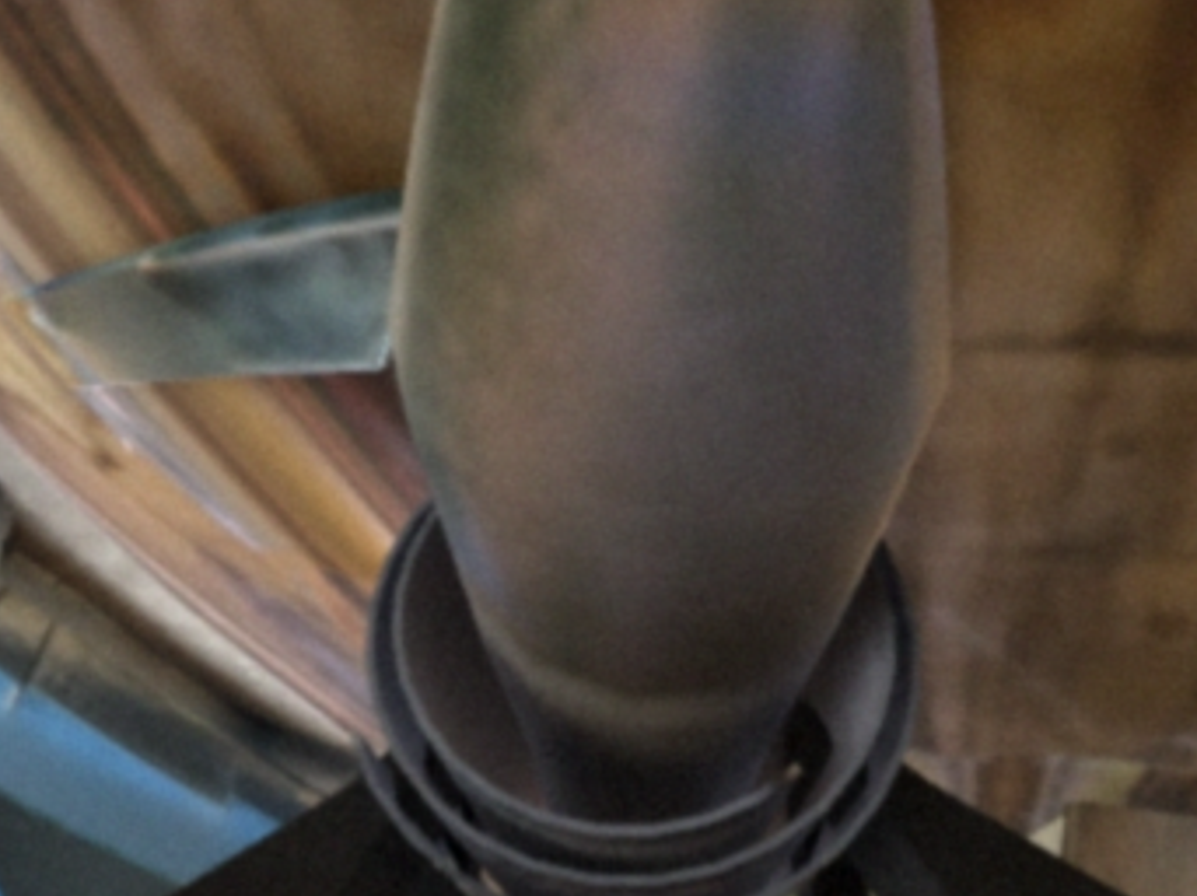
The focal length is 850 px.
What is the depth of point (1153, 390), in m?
0.141
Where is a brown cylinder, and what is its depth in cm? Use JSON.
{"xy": [677, 8], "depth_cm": 2.9}
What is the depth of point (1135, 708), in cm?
23.8
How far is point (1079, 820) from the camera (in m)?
0.259
